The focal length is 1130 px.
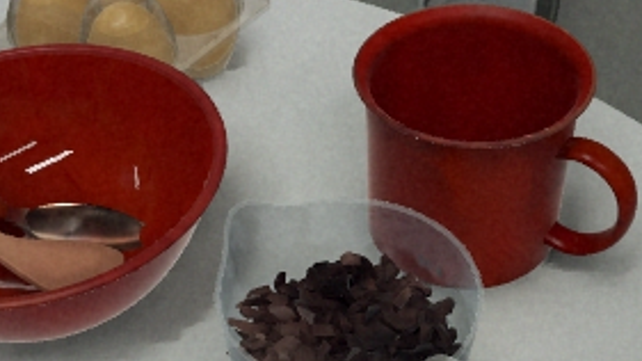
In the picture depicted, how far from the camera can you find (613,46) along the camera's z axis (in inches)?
40.01

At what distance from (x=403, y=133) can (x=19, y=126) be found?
189 mm

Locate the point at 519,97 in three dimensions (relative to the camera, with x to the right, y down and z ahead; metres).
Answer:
(0.082, -0.034, 0.480)

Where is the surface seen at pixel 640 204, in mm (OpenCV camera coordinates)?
(135, 11, 494)

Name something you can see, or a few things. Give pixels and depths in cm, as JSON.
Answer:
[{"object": "wooden spatula", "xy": [83, 261], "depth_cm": 45.5}, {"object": "red mug", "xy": [476, 119], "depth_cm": 49.7}]

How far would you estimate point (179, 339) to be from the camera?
441 millimetres

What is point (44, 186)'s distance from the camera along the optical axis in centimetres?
50.3

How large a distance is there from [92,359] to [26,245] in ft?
0.18

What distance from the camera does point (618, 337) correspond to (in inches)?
17.24

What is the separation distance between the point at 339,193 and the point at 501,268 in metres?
0.09

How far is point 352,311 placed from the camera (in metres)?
0.36

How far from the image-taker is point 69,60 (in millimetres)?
499

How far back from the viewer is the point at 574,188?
1.649 feet

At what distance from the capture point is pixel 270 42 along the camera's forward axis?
1.952 ft
